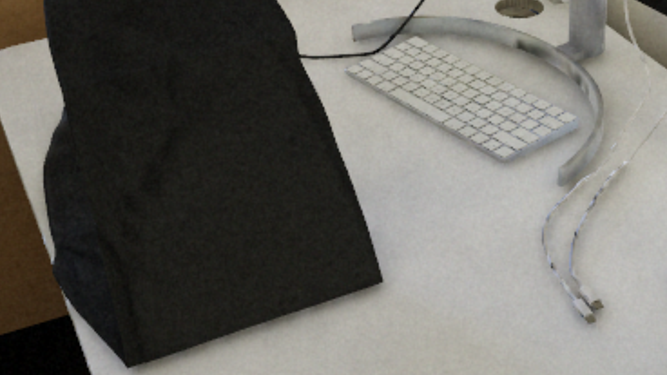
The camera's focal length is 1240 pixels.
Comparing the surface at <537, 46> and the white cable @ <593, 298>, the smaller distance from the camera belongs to the white cable @ <593, 298>.
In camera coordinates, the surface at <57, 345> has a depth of 229.8 centimetres.
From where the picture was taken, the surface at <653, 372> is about 102.8 centimetres away.
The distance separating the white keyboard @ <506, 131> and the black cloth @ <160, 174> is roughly 40.9 centimetres.
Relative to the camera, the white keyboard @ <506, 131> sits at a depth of 133.9 centimetres.
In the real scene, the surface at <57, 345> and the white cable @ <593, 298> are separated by 141.6 centimetres, point to point.
